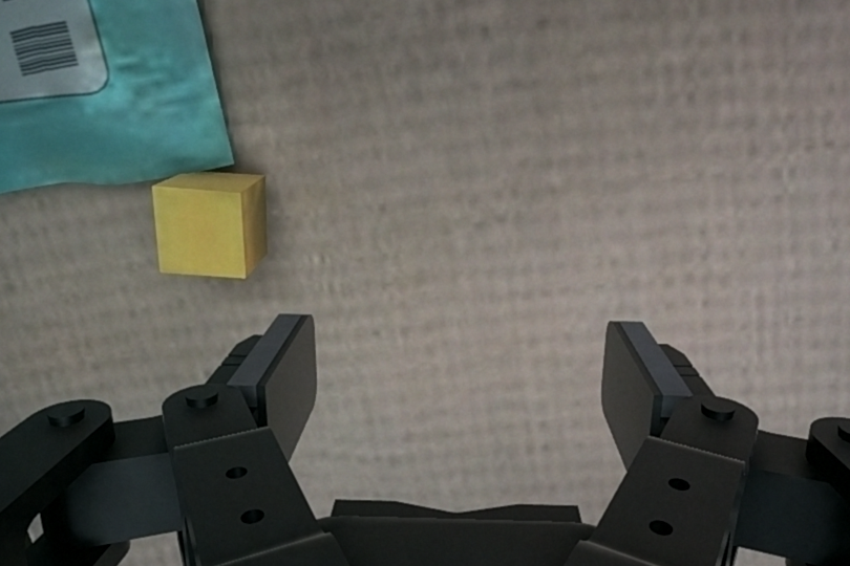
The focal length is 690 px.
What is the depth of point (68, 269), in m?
0.313
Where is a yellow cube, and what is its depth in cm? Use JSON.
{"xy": [231, 207], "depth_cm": 26.5}
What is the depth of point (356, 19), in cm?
27.8
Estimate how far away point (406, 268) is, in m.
0.309
